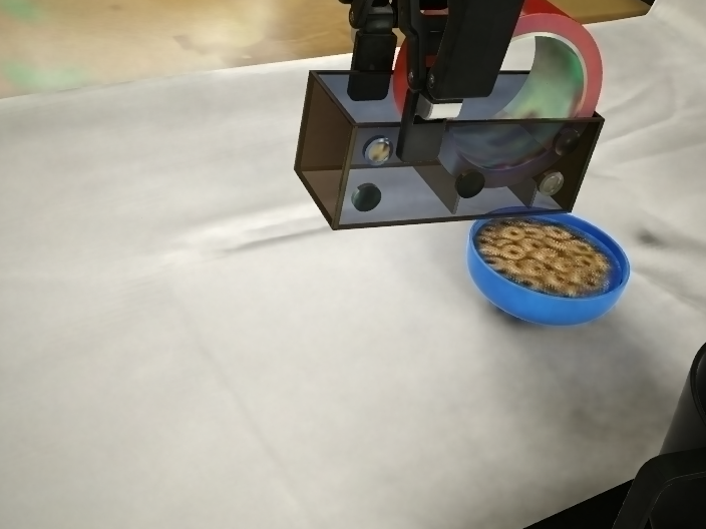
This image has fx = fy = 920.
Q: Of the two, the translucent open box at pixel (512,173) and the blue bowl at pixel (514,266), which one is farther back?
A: The blue bowl.
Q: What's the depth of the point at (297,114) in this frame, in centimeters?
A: ~75.8 cm.
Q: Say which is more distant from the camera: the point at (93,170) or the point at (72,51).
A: The point at (72,51).
